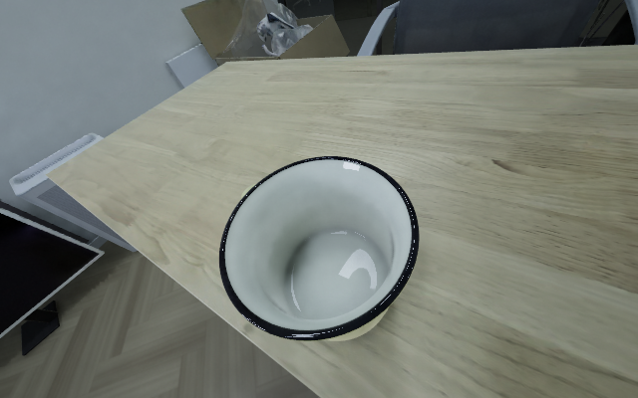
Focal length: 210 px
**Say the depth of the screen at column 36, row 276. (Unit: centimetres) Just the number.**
85.9

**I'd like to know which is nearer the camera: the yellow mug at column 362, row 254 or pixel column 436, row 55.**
yellow mug at column 362, row 254

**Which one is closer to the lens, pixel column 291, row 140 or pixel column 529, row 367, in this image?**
pixel column 529, row 367

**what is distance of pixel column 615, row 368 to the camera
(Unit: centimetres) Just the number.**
10.9

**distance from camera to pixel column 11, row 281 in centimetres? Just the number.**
81.0

